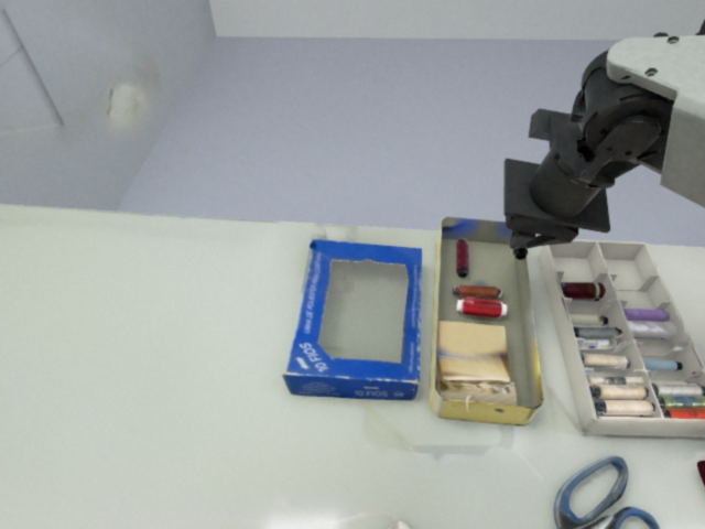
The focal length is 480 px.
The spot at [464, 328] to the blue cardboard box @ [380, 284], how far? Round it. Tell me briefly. Looks like 11 cm.
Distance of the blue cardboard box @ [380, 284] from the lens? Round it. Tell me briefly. Close to 57 cm.
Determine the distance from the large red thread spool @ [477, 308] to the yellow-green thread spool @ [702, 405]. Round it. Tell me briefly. Around 25 cm, point to point.
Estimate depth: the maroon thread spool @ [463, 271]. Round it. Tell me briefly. I'd estimate 61 cm.
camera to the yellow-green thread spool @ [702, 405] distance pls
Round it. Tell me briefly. Around 48 cm.
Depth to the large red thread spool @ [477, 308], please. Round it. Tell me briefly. Depth: 57 cm.
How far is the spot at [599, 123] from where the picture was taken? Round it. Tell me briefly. 34 cm.
